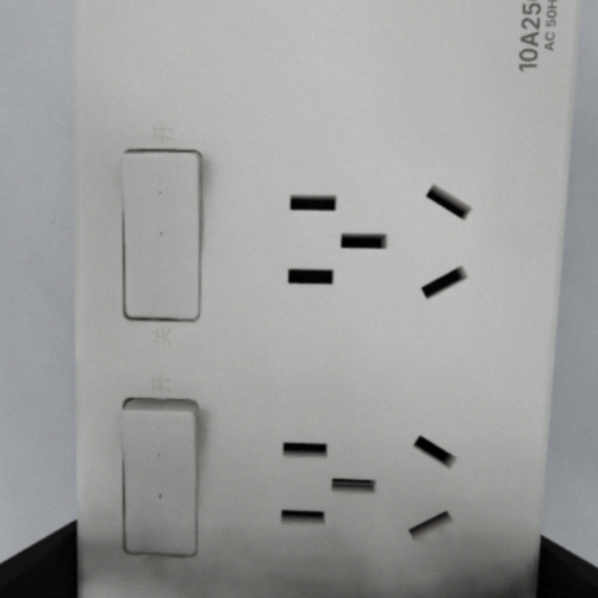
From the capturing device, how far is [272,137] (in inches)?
3.74

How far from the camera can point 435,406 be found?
9.5 cm

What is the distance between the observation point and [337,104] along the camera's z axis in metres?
0.095

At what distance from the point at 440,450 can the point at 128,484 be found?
0.059 metres

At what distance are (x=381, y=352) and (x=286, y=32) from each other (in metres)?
0.057

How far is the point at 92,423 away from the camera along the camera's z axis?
9.5 centimetres

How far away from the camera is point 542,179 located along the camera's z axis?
0.096 metres

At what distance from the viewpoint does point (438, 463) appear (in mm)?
95

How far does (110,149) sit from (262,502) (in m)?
0.069

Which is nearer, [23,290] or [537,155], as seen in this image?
[537,155]

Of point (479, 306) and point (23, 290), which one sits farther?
point (23, 290)

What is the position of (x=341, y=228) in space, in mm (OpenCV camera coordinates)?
(7, -12, 95)

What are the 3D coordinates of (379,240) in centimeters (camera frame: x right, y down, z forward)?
(1.5, -1.1, 10.1)

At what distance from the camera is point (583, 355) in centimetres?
17.8

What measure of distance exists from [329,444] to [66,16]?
0.190 m

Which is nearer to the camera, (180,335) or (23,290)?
(180,335)

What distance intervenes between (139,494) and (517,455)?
69mm

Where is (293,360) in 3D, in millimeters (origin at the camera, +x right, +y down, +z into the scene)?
(-1, 11, 95)

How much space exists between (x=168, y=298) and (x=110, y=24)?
1.89 inches

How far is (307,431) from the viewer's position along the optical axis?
0.095 meters

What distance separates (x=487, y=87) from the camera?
0.095 m
